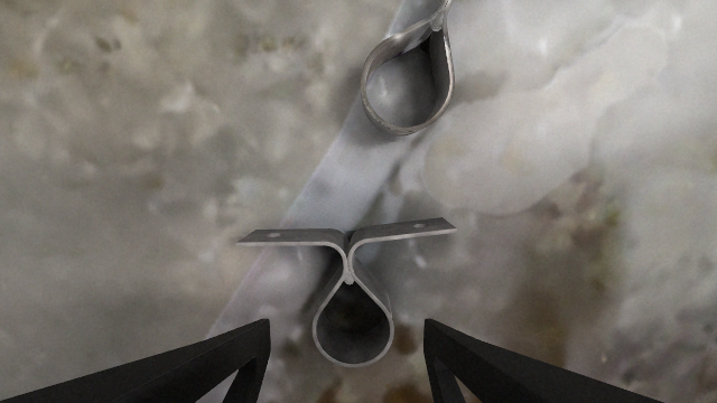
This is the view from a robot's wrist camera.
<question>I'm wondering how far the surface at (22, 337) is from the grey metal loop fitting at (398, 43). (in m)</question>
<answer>approx 0.252 metres</answer>
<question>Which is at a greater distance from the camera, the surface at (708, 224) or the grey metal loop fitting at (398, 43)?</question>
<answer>the surface at (708, 224)</answer>
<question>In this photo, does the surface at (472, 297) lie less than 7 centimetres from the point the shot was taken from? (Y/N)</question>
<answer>N</answer>
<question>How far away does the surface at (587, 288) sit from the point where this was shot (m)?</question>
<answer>Looks like 0.149 metres.</answer>
